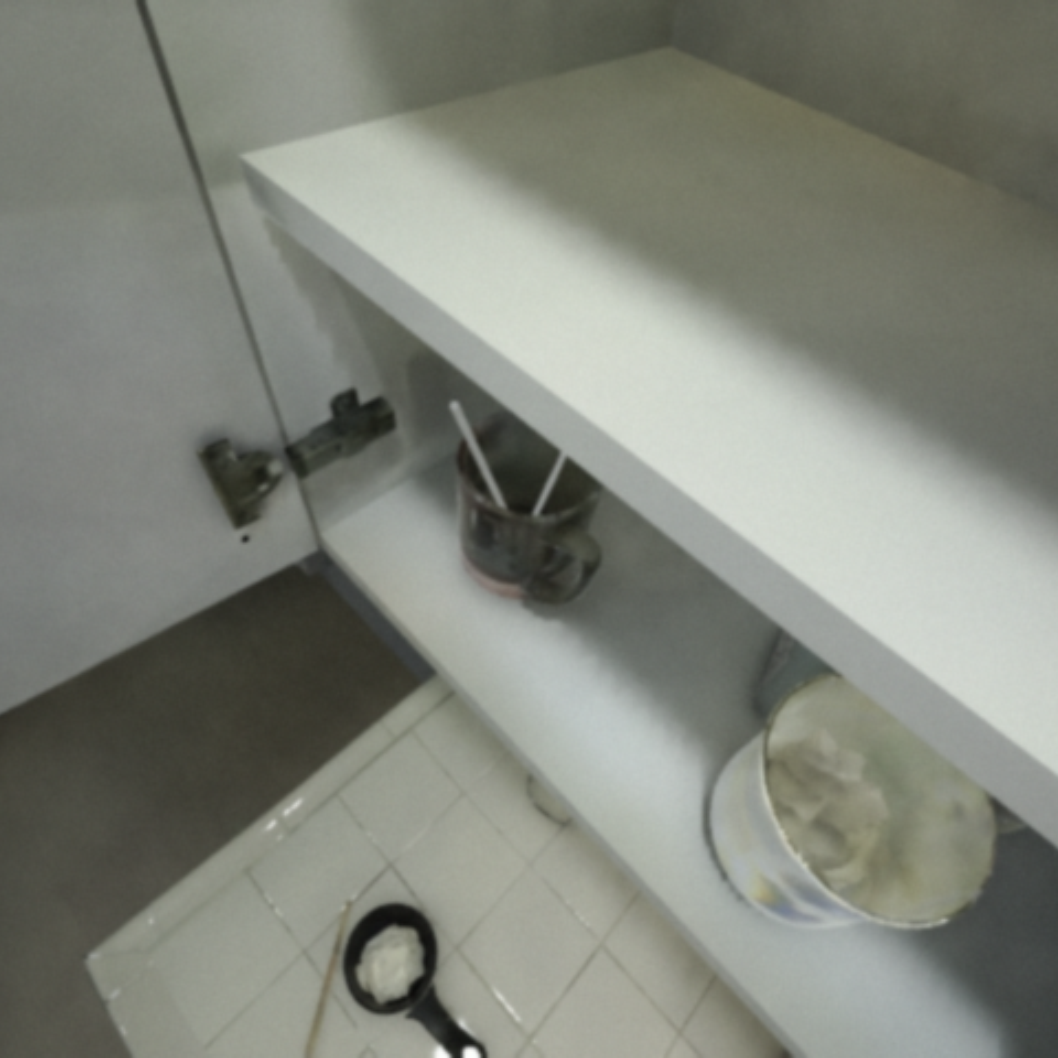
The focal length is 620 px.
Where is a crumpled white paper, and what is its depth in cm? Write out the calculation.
Position in the image: (400, 959)
Opposite edges: (370, 940), (412, 981)
Span in the image = sqrt((412 - 370)**2 + (981 - 940)**2) = 59 px
Physical span ~ 5.9 cm
Distance from the camera = focal length * physical span / span in the image = 620 * 5.9 / 59 = 62.0 cm
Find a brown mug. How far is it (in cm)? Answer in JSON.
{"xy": [530, 488], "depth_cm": 40.7}
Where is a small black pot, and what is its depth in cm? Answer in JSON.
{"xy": [452, 1041], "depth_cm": 58.5}
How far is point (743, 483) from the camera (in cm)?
15.9
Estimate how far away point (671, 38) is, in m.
0.356
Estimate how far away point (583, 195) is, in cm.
24.1
